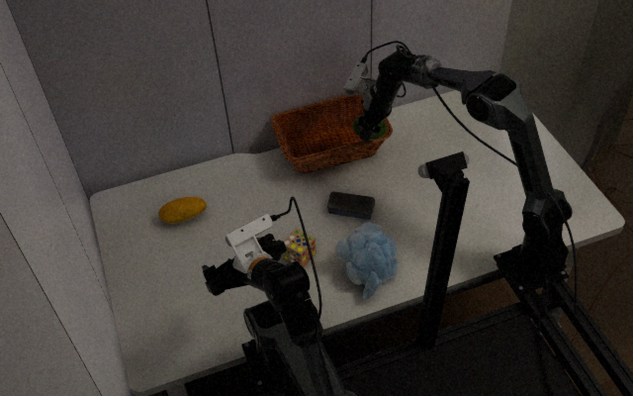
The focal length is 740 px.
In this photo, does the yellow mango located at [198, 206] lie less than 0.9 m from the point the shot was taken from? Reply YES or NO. NO.
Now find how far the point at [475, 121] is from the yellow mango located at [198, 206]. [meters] 0.79 m.
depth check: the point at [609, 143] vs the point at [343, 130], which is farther The point at [609, 143].
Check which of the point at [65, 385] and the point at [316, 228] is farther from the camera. The point at [316, 228].
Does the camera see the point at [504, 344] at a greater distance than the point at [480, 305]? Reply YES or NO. NO.
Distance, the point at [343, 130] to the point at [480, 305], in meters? 0.88 m.
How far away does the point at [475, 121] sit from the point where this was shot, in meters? 2.02 m.
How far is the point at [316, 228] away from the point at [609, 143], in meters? 1.68 m.
